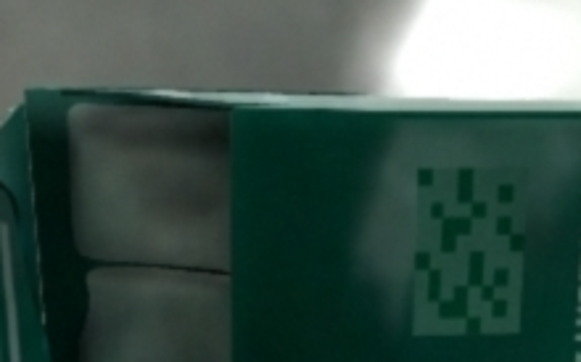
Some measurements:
Is it the case that the surface at (444, 244) is closer to the camera than the surface at (471, 3)? Answer in JSON.
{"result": true}
For this image, determine the depth of the surface at (542, 25). Answer in centimeters. Answer in JSON.
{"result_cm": 22.4}
Which of these is closer to the viewer: the surface at (513, 297) or the surface at (355, 83)? Answer in JSON.
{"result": "surface at (513, 297)"}
Give the depth of the surface at (365, 244) relative to the camera. Answer in centimeters. Answer in JSON.
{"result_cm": 11.4}
Compute the depth of the surface at (492, 220) in camera coordinates. Answer in centimeters. Answer in JSON.
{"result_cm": 11.4}
